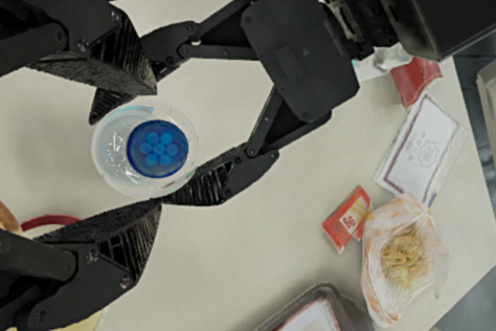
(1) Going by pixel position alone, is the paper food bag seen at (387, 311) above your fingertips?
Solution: No.
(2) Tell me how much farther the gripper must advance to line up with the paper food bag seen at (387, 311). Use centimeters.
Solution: Estimated 27.0 cm.
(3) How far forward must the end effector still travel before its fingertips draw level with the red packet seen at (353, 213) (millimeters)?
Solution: About 310 mm.
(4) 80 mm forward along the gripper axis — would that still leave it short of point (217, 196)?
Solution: no
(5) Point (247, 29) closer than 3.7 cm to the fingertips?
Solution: no
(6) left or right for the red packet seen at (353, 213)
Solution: Looks like right.
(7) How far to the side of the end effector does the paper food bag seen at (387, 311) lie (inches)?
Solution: That's 6.7 in right.
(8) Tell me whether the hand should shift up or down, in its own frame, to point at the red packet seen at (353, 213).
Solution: It's down in the gripper's frame.
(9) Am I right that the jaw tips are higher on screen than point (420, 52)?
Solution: No.
